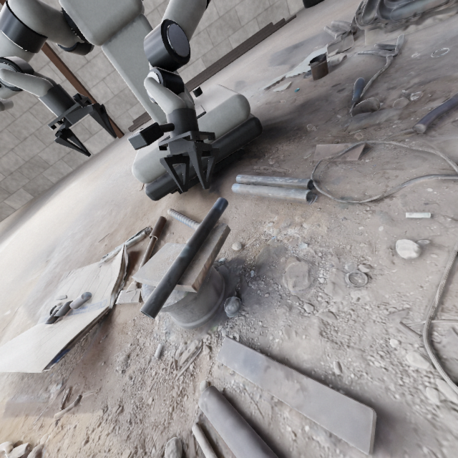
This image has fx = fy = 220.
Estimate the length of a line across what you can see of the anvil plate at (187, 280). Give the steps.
Physical size ≈ 15.3 cm
Opposite edges: (185, 291), (227, 225)
Apparent size = sqrt((227 - 185)^2 + (291 - 225)^2) = 78 px
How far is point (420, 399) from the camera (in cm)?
24.8
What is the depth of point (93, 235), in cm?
112.2
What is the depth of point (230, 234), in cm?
58.9
